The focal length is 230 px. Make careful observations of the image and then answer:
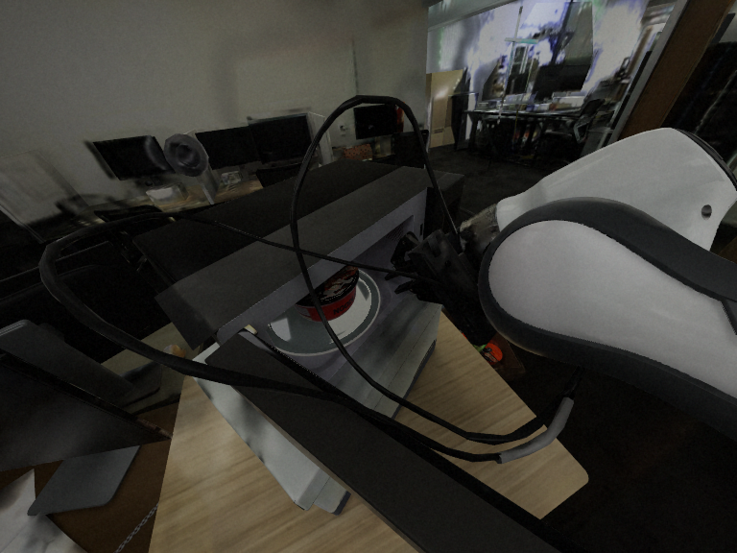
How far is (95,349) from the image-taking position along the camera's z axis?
74.6 centimetres

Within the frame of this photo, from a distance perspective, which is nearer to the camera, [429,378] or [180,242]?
[180,242]

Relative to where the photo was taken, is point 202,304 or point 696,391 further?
point 202,304

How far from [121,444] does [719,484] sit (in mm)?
2237

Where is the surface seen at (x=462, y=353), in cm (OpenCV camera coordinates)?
(30.3, 25.1, 75.4)

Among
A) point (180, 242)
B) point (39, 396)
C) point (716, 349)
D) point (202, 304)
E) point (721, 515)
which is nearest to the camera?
point (716, 349)

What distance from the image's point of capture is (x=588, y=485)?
1.062m

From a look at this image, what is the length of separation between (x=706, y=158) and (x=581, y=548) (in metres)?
0.232

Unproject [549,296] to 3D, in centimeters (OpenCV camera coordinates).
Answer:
(9.8, 1.1, 12.7)

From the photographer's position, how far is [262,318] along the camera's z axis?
0.216 m

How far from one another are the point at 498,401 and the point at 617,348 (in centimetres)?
65.8

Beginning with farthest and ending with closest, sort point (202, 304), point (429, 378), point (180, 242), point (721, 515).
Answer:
1. point (721, 515)
2. point (429, 378)
3. point (180, 242)
4. point (202, 304)

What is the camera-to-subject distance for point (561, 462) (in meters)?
0.532

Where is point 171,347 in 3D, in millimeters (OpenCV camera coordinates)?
(-741, 265, 874)

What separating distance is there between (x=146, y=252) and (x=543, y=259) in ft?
1.326

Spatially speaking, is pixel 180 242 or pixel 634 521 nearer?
pixel 180 242

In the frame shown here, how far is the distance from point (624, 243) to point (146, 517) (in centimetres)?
99.1

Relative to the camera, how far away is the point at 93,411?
0.432 meters

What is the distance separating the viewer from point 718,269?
0.306 feet

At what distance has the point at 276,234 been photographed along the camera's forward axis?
29.4 centimetres

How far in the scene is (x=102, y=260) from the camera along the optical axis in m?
0.695

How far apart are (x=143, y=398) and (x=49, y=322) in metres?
0.337

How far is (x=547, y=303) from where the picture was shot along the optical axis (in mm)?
127
